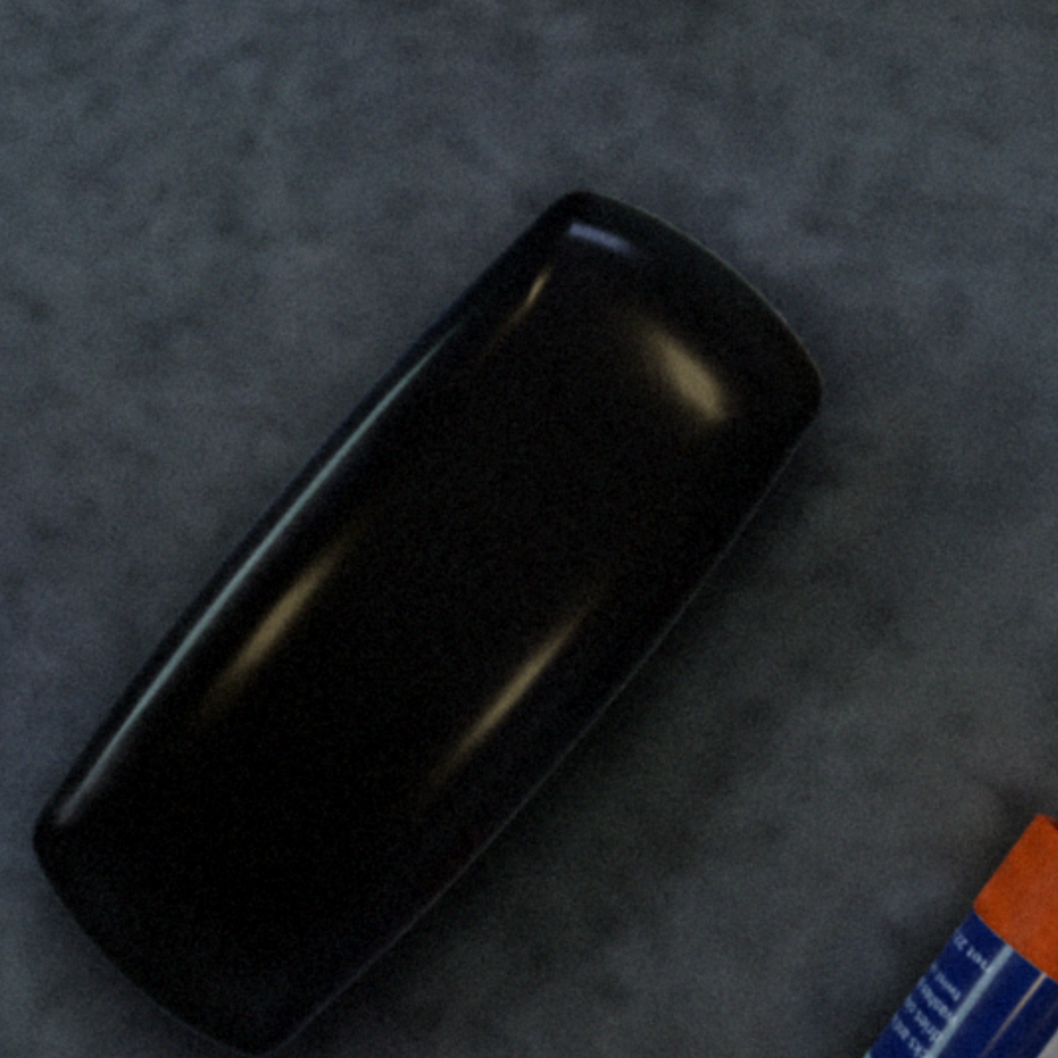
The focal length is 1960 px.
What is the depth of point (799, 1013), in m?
0.316
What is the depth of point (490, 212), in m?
0.373
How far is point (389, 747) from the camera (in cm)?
32.1
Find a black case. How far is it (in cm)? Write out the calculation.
Position in the image: (472, 650)
Endpoints: (123, 976), (728, 263)
Size in pixels = √((728 - 123)² + (976 - 263)²) = 935 px
True size ≈ 15.7 cm
Depth = focal length · true size / size in pixels = 1960 · 15.7 / 935 = 32.9 cm
